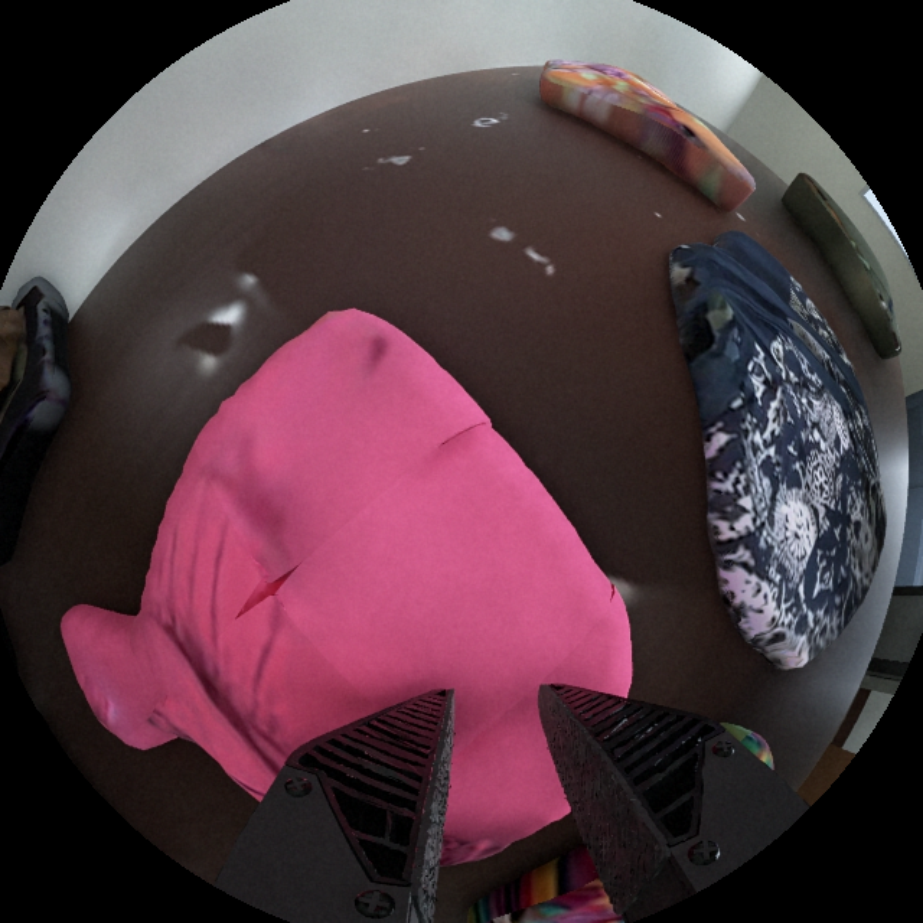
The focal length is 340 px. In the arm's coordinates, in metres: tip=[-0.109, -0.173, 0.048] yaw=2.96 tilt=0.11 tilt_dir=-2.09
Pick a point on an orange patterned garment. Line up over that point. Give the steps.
Orange patterned garment: at (678, 149)
Going straight down, the gripper lands at: (494, 691)
Gap right in the image ≈ 0.182 m
Gap up in the image ≈ 0.358 m
Image right, in the arm's axes = (cos(yaw), sin(yaw)) = (cos(2.96), sin(2.96)) = (-0.984, 0.181)
Image up, in the arm's axes = (-sin(yaw), cos(yaw)) = (-0.181, -0.984)
Move = gap right × image right + gap up × image up = 0.182 × (-0.984, 0.181) + 0.358 × (-0.181, -0.984) = (-0.244, -0.319) m
Target = tip + move = (-0.109, -0.173) + (-0.244, -0.319) = (-0.353, -0.492) m
Length of the move = √((-0.244)² + (-0.319)²) = 0.402 m
Lined up before moving (within 0.02 m)? 0.402 ≥ 0.02, so no
